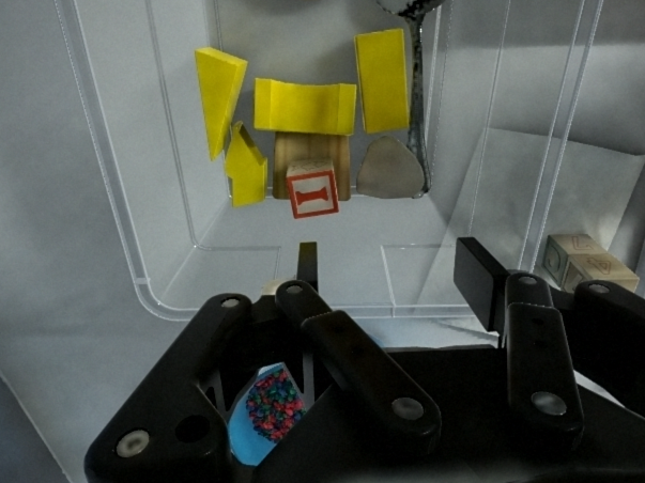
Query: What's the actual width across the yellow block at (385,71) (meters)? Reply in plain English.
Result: Maybe 0.029 metres.
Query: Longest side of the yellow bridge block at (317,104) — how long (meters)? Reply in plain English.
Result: I make the yellow bridge block at (317,104) about 0.062 metres.
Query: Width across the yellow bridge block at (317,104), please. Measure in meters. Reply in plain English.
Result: It's about 0.030 metres across.
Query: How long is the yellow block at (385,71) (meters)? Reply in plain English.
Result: I make the yellow block at (385,71) about 0.059 metres.
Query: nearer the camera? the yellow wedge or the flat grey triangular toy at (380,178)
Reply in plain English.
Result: The yellow wedge is closer.
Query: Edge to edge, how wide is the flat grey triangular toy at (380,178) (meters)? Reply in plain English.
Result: I'd put it at 0.043 metres.
